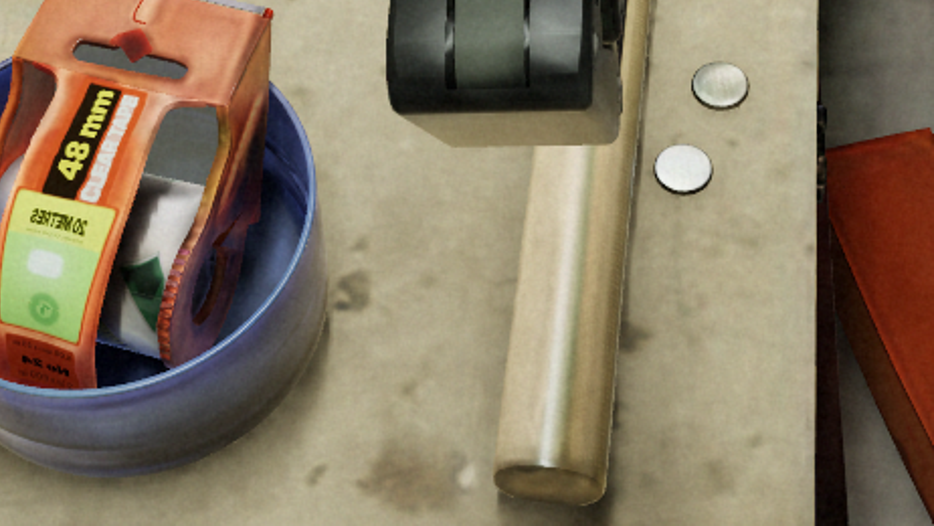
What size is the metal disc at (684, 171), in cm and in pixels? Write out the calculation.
Actual span ≈ 1.6 cm
Edges: (663, 150), (703, 190)
Apparent span = sqrt((703 - 663)^2 + (190 - 150)^2) = 57 px
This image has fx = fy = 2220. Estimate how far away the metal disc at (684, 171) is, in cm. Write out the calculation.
Depth = focal length * actual span / apparent span = 2220 * 1.6 / 57 = 62.3 cm
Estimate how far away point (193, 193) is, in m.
0.55
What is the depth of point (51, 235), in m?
0.53
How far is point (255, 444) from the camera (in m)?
0.56
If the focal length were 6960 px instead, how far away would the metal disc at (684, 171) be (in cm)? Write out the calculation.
Depth = focal length * actual span / apparent span = 6960 * 1.6 / 57 = 195.4 cm
